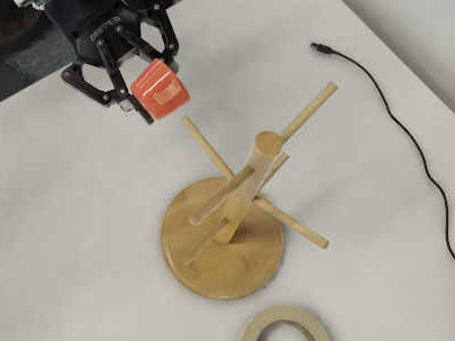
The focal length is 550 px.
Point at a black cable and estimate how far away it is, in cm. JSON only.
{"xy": [314, 44], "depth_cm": 89.5}
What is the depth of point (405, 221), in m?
0.780
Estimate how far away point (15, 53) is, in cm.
169.8
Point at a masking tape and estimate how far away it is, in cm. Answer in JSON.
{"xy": [316, 334], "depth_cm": 68.4}
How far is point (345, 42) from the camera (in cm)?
90.8
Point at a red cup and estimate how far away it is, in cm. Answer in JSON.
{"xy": [172, 95], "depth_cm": 54.1}
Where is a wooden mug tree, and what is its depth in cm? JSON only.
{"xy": [242, 239], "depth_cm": 74.1}
